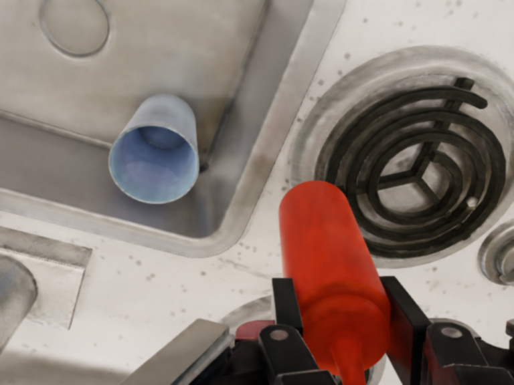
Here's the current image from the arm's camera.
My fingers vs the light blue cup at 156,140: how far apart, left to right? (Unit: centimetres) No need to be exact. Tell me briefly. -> 9 cm left or so.
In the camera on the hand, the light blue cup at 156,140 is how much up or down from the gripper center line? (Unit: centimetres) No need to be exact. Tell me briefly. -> 3 cm up in the wrist view.
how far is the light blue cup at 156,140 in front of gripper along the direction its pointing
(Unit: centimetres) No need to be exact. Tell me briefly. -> About 16 cm.
